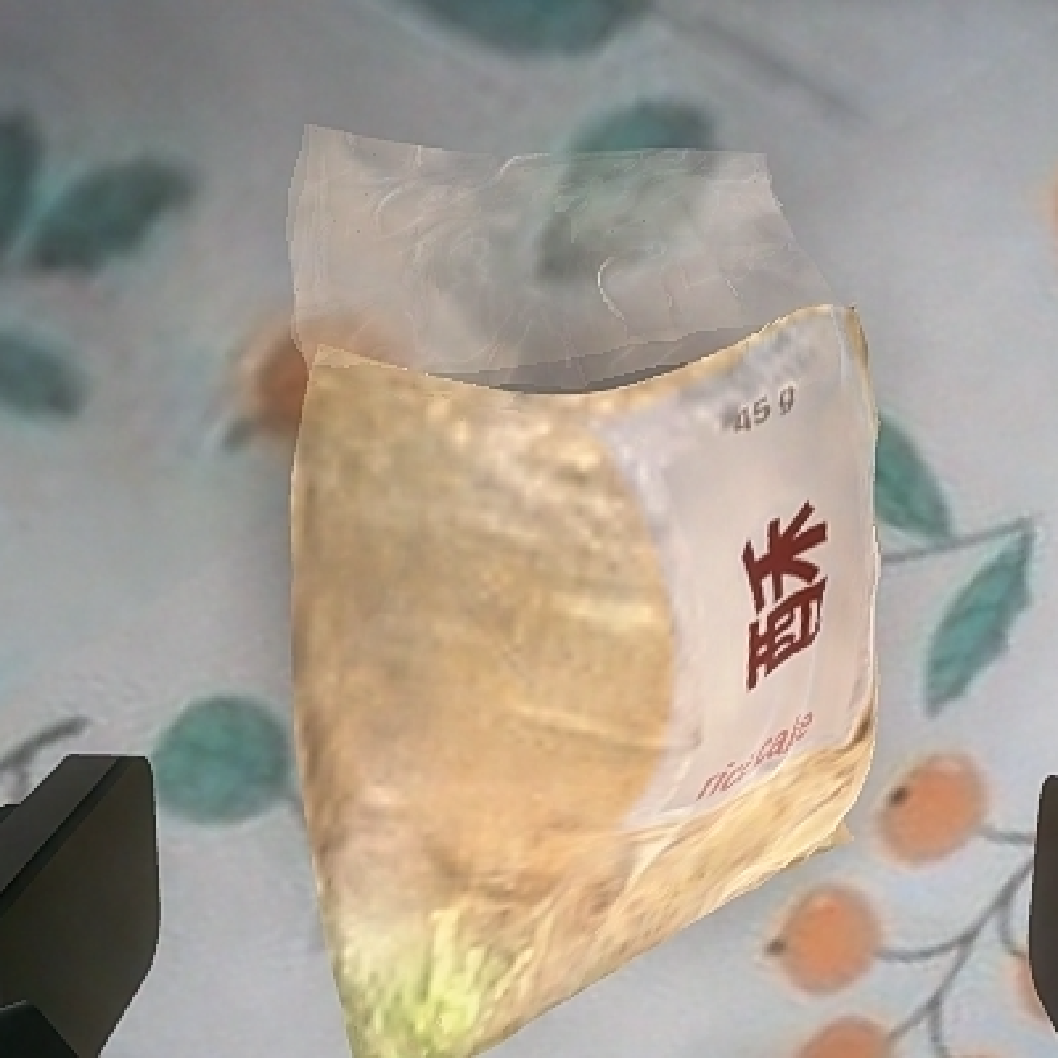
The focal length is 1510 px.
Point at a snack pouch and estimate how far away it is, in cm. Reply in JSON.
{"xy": [546, 564], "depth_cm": 16.3}
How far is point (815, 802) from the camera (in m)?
0.22
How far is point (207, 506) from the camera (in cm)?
22.8
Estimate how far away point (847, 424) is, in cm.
18.7
